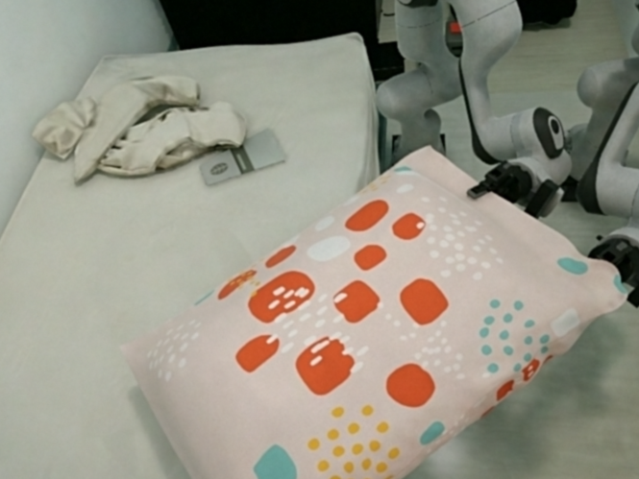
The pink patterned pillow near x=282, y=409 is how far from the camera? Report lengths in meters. about 0.7 m
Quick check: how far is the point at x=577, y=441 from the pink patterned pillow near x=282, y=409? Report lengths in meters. about 0.9 m
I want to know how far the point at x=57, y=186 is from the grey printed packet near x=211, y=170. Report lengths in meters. about 0.4 m
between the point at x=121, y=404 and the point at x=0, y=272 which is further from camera the point at x=0, y=272
